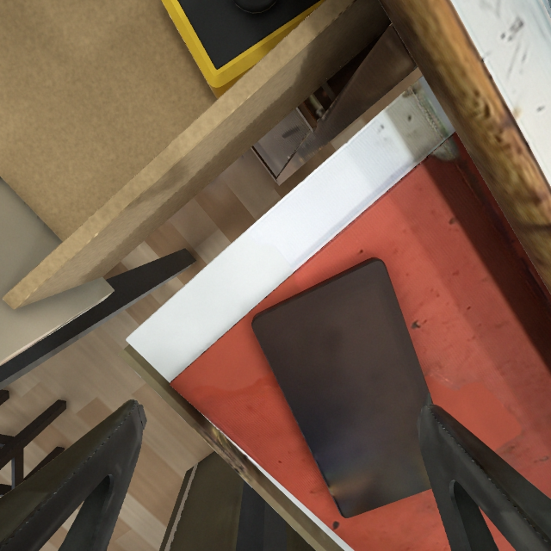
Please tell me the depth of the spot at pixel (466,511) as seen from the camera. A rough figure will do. It's roughly 8 centimetres from the lens.
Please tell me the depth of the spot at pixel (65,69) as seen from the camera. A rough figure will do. It's roughly 21 centimetres from the lens.
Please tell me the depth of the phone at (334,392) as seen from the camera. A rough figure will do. It's roughly 17 centimetres from the lens.
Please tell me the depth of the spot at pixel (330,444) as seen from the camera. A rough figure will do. It's roughly 17 centimetres from the lens.
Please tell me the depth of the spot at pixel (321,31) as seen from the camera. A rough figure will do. It's roughly 13 centimetres from the lens.
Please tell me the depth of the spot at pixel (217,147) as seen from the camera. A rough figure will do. It's roughly 17 centimetres from the lens.
